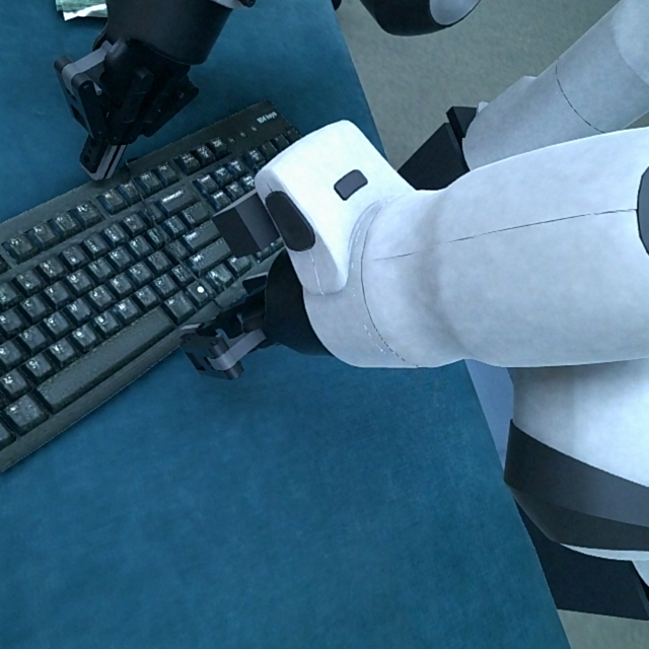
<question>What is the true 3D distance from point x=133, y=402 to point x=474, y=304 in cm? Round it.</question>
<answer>about 31 cm</answer>
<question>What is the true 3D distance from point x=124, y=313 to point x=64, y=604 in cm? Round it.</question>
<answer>about 21 cm</answer>
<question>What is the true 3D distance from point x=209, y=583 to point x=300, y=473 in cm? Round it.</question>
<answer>about 11 cm</answer>
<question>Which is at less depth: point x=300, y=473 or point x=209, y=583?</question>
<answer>point x=209, y=583</answer>
